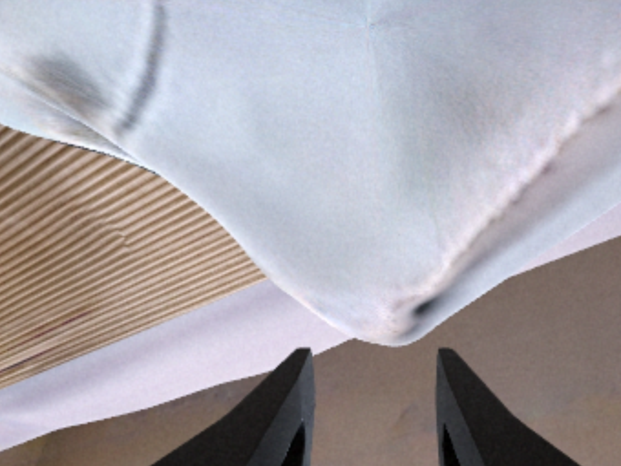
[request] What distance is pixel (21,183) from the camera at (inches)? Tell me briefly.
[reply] It's roughly 15.6 inches from the lens.
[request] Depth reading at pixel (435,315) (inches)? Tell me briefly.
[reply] It's about 12.2 inches away.
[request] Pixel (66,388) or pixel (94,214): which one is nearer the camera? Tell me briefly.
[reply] Pixel (94,214) is closest.
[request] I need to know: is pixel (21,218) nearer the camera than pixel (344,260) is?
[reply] no
